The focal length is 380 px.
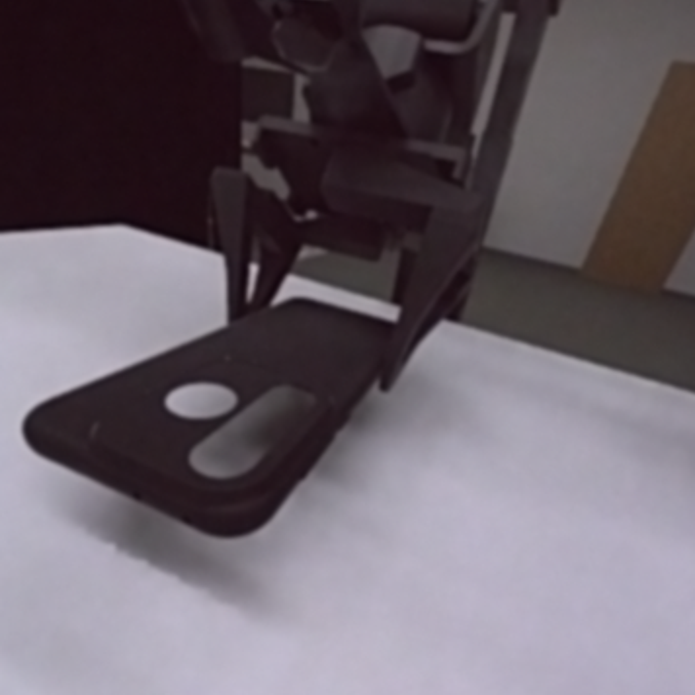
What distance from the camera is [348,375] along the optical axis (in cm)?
15.7

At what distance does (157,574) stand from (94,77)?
1.42 metres

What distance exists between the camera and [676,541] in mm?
143

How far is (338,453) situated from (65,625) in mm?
107

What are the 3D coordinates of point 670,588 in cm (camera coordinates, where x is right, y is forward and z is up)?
(12.3, 12.2, -9.4)

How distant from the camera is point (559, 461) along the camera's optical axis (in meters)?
0.18

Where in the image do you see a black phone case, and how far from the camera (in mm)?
(157, 446), 100 mm

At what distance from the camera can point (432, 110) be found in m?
0.20

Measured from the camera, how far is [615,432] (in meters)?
0.22

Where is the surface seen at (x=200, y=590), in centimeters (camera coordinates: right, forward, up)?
(-4.2, 10.7, -7.6)

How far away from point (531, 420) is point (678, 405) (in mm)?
146

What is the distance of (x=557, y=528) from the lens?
143mm

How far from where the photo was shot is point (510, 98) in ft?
2.13

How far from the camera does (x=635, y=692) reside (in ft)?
0.29
